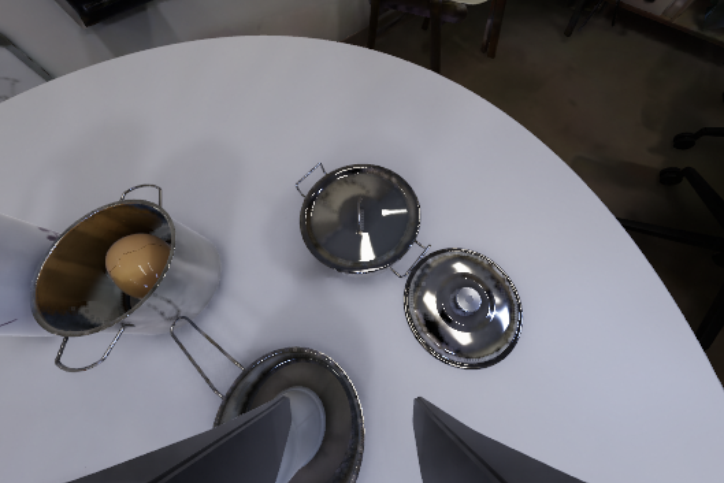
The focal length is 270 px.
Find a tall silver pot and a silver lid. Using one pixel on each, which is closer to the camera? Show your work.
Tall silver pot: pixel (71, 308), depth ~ 19.1 cm
Silver lid: pixel (450, 290), depth ~ 21.3 cm
Comparison: 19.1 < 21.3
Closer to the camera: tall silver pot
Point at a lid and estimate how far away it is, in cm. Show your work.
Position in the image: (370, 219)
Edges: (301, 218), (421, 218)
Apparent size = 421 - 301 = 120 px
Real size ~ 9.7 cm
Distance from the camera = focal length * real size / apparent size = 270 * 9.7 / 120 = 21.8 cm
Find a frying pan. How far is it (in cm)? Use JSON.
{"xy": [312, 482], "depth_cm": 17.6}
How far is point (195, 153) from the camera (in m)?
0.309
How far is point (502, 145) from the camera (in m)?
0.288
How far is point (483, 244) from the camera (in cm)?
24.1
